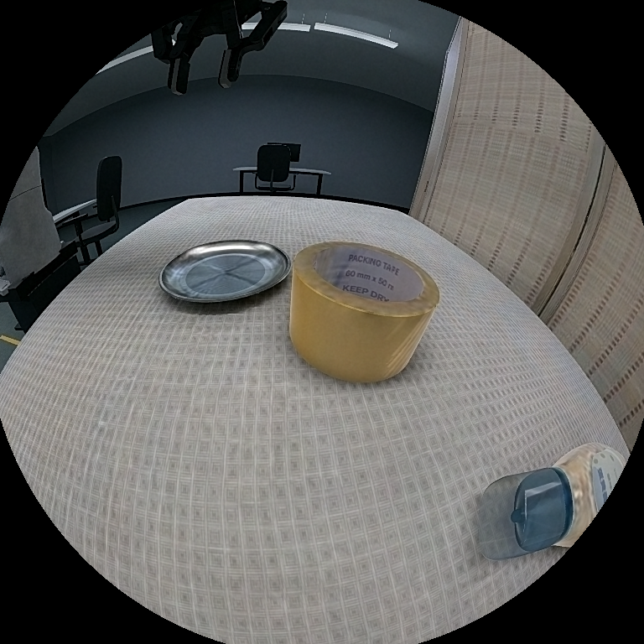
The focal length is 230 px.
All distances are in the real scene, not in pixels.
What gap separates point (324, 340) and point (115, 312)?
0.197 meters

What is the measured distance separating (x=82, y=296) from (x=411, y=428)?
344 millimetres

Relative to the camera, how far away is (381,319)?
108 millimetres

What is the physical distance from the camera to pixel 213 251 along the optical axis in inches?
9.97

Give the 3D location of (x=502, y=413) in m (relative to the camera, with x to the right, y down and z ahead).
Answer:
(0.134, 0.068, 0.126)

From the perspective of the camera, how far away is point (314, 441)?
10.7cm

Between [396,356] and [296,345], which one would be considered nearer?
[396,356]

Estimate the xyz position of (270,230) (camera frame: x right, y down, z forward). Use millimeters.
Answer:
(-83, -148, 346)

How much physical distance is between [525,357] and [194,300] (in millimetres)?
322

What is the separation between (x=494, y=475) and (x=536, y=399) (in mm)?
102

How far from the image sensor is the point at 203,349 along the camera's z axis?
0.143 meters

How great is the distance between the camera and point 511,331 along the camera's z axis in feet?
0.699

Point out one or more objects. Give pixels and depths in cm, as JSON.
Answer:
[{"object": "metal plate", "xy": [241, 259], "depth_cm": 24.8}]

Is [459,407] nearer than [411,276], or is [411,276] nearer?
[459,407]

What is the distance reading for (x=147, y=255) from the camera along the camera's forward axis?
24.7cm

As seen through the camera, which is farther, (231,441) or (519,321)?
(519,321)

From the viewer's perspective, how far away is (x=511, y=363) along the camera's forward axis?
16.9cm

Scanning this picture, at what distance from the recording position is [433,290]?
0.134 m
